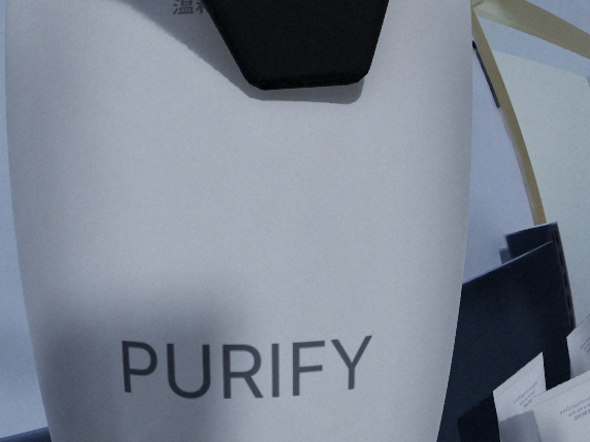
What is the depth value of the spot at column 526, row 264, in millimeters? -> It's roughly 418 millimetres from the lens.
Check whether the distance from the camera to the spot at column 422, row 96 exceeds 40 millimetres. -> yep
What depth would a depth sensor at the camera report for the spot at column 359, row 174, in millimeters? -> It's about 54 millimetres away.
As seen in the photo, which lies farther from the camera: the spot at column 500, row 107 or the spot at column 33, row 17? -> The spot at column 500, row 107 is deeper.
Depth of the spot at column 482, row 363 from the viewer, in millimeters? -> Depth: 353 millimetres.
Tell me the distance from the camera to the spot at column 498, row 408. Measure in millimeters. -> That's 282 millimetres.
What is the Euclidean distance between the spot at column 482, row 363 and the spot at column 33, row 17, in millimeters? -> That's roughly 388 millimetres.
